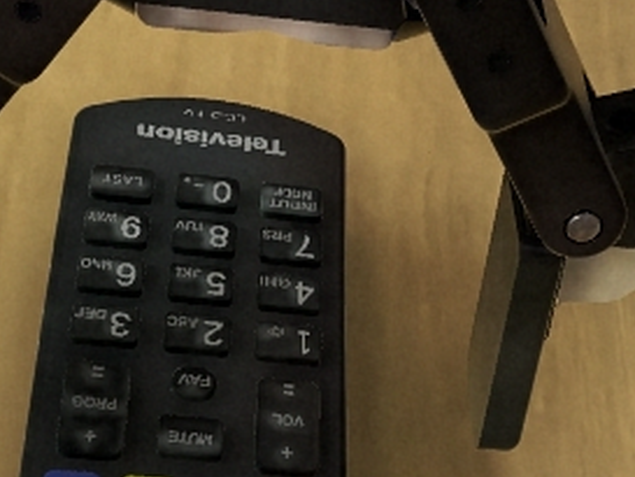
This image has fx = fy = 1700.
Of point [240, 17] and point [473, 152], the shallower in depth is point [240, 17].
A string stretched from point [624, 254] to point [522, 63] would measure 4.0 cm.
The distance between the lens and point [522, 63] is 20.1 cm.
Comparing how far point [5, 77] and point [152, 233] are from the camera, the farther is point [152, 233].
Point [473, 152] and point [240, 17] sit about 15.2 cm from each other.
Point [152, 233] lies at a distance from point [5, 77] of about 9.0 cm.
